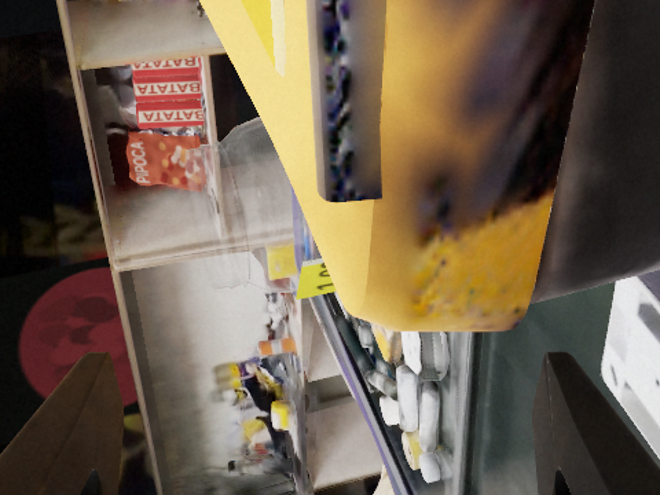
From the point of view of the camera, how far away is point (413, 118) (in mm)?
108

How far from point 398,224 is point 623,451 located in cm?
3.6

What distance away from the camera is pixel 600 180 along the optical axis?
12.4cm

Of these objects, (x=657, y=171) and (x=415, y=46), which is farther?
(x=657, y=171)

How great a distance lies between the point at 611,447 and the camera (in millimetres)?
107

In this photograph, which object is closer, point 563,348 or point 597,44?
point 597,44

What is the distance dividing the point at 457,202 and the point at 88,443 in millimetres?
53

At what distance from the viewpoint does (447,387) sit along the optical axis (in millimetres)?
788

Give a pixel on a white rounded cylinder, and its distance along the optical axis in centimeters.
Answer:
[426,398], 80.8 centimeters

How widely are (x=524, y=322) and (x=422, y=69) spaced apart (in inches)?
21.15

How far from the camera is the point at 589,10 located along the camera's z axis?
10.2 cm

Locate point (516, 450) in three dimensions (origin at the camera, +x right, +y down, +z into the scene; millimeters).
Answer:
(131, 143, 688)

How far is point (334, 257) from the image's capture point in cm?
13.0

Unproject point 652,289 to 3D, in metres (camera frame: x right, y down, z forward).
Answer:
(0.124, 0.016, 0.377)

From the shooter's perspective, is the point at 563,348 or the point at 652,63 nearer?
the point at 652,63

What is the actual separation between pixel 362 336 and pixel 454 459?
0.235 m

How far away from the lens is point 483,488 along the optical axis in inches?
30.81

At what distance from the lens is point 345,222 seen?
0.404 ft
